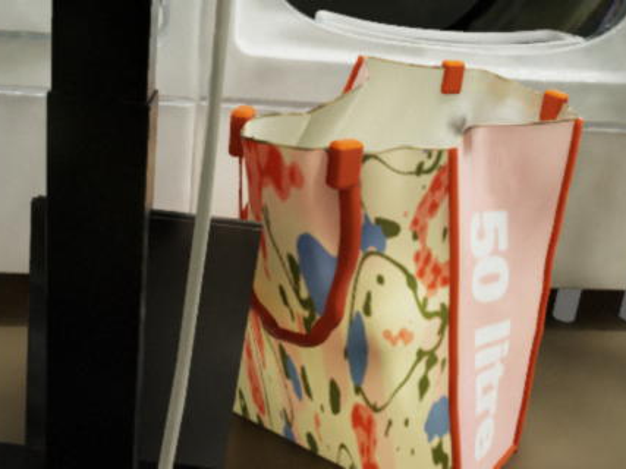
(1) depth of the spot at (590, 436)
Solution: 1161 millimetres
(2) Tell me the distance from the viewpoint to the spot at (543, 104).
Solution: 1116 millimetres
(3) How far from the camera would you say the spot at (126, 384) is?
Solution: 781 millimetres
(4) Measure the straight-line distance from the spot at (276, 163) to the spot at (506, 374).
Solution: 421 millimetres
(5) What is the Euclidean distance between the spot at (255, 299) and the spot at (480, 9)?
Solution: 1107 millimetres
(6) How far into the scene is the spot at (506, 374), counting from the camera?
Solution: 1020 millimetres
